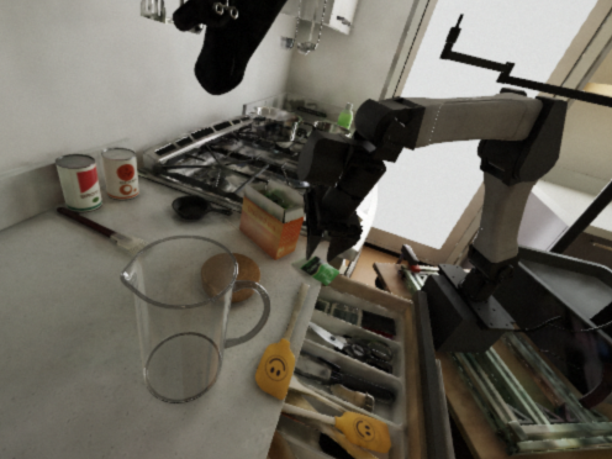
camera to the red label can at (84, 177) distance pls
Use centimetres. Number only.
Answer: 58.1
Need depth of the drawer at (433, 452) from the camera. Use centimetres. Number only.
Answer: 46.5
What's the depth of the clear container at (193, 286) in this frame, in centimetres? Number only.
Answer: 40.0
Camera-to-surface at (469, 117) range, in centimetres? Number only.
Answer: 40.3
